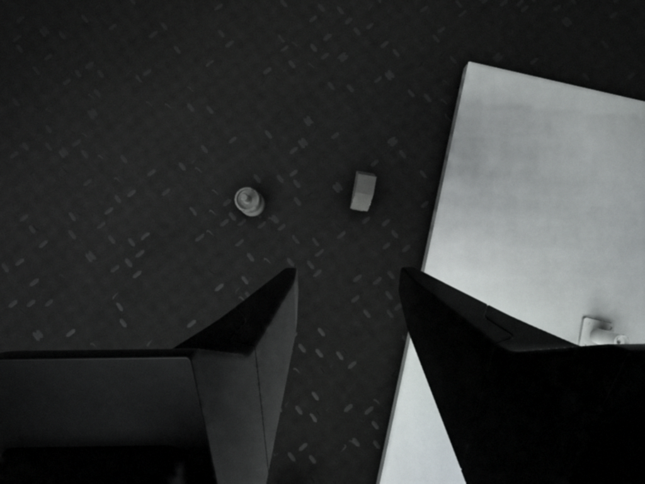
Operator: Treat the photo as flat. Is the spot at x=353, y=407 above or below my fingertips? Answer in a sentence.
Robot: The spot at x=353, y=407 appears below the fingertips in the photo.
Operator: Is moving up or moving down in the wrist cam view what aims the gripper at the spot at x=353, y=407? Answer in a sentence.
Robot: The answer is down.
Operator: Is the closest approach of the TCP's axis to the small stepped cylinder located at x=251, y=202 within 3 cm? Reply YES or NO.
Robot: NO
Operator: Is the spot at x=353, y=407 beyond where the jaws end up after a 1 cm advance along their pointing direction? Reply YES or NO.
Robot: YES
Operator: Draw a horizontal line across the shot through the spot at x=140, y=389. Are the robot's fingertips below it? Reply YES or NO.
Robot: NO.
